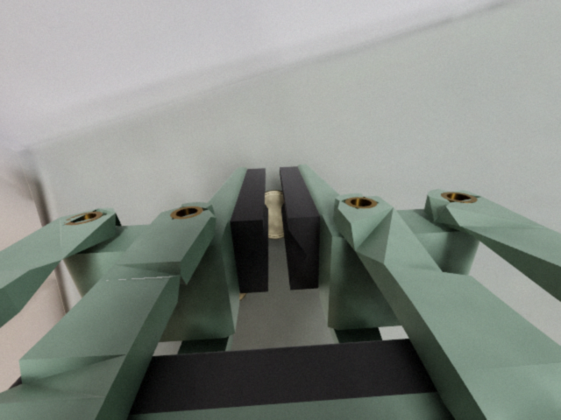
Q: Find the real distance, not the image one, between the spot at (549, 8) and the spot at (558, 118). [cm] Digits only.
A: 6.1
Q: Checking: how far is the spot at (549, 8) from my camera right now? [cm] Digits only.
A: 13.4
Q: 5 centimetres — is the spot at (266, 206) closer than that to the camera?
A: No.
